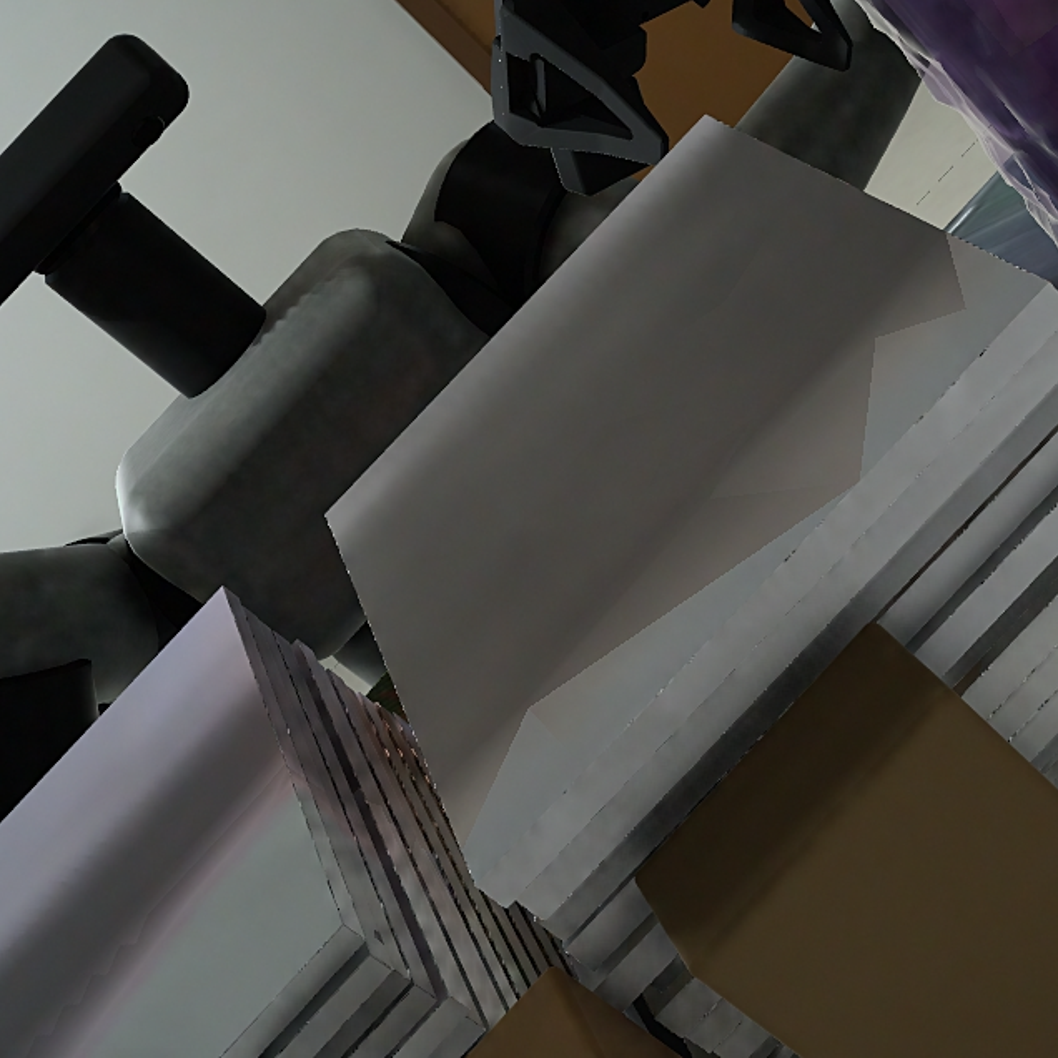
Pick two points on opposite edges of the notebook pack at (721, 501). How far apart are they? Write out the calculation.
True size: about 16.7 cm
Edges: (440, 798), (968, 242)
Apparent size = sqrt((968 - 440)^2 + (798 - 242)^2) = 767 px
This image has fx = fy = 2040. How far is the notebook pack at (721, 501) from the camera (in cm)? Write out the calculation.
Distance = focal length * true size / apparent size = 2040 * 16.7 / 767 = 44.4 cm
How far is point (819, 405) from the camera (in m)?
0.441
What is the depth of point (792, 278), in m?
0.494
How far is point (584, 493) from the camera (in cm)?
49.6
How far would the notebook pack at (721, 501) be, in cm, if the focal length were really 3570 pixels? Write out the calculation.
Distance = focal length * true size / apparent size = 3570 * 16.7 / 767 = 77.7 cm
